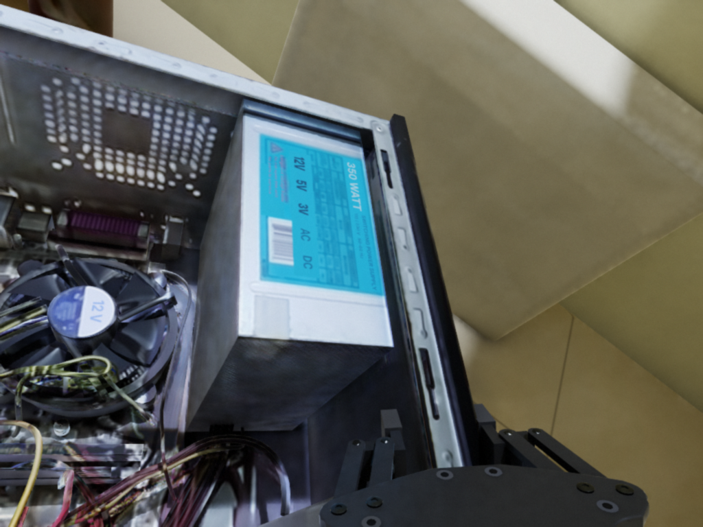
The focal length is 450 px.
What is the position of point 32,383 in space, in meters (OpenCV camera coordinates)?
(-0.173, 0.065, 0.244)

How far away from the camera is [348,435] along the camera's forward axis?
268 millimetres

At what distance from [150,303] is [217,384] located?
8.0 centimetres

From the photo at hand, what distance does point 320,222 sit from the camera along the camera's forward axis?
0.228m

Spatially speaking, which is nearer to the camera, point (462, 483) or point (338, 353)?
point (462, 483)

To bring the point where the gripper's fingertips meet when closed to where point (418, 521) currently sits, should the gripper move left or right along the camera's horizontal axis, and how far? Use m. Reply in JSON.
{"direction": "left", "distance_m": 0.017}

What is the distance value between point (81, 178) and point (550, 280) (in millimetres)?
366

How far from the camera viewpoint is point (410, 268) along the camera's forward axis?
21.9 centimetres

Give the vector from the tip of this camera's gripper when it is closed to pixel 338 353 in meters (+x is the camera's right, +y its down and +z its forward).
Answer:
(-0.041, -0.030, 0.010)

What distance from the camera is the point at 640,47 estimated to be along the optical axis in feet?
1.182

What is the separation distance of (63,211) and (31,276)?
2.22 inches

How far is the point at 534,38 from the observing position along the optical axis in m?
0.289

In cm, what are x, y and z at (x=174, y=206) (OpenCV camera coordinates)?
(-12.9, -4.1, 32.7)

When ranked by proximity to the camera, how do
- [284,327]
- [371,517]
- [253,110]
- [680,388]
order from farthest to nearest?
[680,388], [253,110], [284,327], [371,517]

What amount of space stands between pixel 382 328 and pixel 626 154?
0.217m

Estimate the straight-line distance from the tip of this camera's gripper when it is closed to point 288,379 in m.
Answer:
0.075

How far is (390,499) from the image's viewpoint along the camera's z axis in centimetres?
12.7

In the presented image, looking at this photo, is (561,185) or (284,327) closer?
(284,327)

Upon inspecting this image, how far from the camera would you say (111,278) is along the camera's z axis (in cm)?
28.3

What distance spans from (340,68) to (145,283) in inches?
8.60

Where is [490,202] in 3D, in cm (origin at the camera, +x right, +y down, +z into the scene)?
(11.3, -5.0, 36.7)

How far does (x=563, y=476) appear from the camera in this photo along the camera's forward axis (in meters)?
0.134

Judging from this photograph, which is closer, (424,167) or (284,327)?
(284,327)

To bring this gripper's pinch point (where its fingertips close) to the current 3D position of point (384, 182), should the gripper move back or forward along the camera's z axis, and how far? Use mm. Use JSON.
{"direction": "forward", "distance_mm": 52}

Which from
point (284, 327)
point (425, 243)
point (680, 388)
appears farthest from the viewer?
point (680, 388)

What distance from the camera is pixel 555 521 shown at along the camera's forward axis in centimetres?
11.5

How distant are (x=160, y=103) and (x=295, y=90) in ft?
0.522
